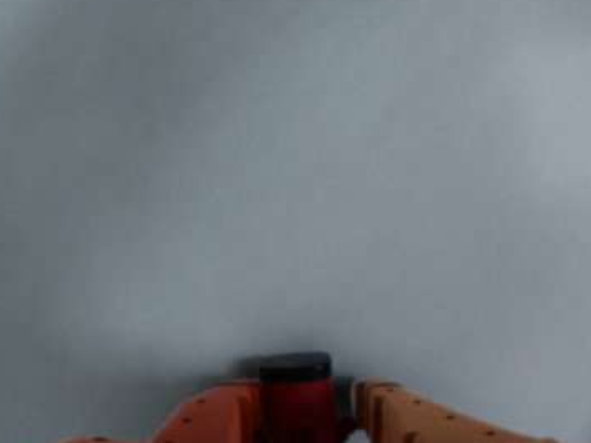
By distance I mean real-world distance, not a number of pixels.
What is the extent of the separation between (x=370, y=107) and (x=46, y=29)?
95 mm

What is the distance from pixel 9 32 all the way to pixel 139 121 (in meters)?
0.06

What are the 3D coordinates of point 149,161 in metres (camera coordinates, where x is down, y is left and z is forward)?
(-0.014, 0.036, 0.101)

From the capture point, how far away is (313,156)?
0.10 m

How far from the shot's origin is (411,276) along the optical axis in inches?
3.93

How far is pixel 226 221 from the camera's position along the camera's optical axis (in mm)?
101

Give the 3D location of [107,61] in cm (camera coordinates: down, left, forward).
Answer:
(-4.1, 5.0, 10.0)

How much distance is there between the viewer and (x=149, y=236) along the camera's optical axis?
0.10 meters

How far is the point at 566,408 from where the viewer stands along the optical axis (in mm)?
100

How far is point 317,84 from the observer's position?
9.8cm

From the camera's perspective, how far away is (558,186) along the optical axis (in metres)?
0.10

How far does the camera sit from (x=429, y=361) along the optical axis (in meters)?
0.10

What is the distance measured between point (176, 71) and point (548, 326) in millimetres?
118

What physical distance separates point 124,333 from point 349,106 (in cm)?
8.1
